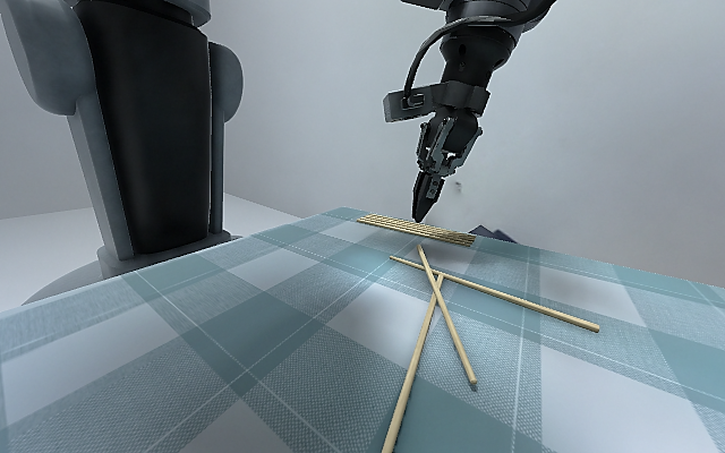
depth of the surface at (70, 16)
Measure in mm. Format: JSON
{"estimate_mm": 297}

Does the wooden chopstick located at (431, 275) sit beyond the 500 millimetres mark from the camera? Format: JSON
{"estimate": false}

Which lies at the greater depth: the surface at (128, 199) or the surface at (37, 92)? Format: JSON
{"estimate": "surface at (128, 199)"}

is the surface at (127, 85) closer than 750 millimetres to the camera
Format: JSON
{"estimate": true}

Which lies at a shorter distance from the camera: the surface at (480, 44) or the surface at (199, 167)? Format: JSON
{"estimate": "surface at (480, 44)"}

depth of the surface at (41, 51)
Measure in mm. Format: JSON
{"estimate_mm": 288}

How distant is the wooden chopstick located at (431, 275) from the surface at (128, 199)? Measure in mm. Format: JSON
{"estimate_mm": 547}

